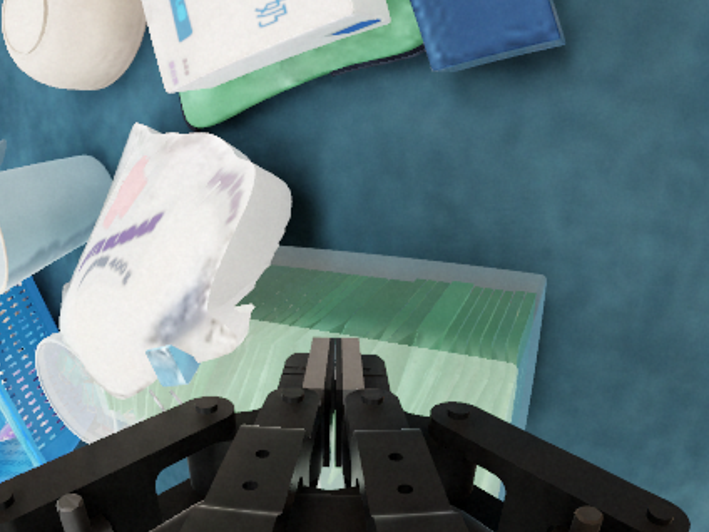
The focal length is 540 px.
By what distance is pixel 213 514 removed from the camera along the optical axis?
65mm

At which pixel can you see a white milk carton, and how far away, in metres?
(266, 12), 0.217 metres

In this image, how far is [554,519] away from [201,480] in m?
0.07

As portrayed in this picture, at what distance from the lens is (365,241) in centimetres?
29.8

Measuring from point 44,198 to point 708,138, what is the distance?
37.0cm

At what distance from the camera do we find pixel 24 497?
0.07 metres

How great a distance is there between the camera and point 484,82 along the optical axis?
0.24m

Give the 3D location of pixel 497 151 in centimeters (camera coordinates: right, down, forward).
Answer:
(6.8, -5.6, 25.1)

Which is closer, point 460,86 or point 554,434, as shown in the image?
point 460,86

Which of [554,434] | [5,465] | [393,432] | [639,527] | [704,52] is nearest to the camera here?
[639,527]

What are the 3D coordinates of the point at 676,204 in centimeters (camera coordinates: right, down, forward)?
(14.9, -3.3, 22.0)

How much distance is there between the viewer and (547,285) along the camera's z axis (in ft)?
0.86

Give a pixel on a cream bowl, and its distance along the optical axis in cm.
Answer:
(79, 10), 27.0 cm

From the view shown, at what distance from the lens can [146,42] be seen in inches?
12.35

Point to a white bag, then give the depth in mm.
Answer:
(188, 251), 238 mm

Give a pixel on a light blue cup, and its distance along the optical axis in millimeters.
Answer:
[74, 198], 330 millimeters

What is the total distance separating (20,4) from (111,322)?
219 mm

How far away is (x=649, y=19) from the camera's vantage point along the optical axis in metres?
0.20

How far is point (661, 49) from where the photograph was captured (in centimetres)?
20.1

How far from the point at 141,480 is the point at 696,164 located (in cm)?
24.6

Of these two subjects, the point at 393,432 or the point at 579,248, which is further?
the point at 579,248
